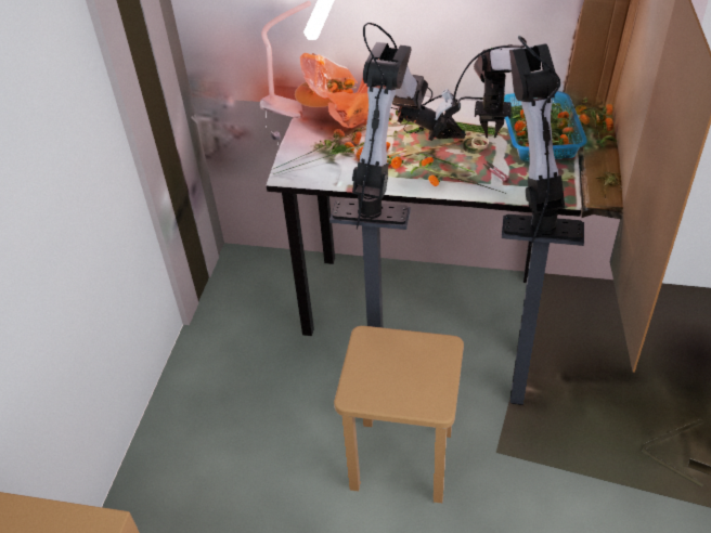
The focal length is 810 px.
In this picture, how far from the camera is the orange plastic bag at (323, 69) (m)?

2.45 metres.

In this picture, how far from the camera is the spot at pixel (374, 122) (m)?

2.06 metres.

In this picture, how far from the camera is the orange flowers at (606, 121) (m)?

2.38 metres.

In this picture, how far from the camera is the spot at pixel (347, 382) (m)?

2.19 metres.

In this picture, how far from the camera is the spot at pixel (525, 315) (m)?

2.34 metres.

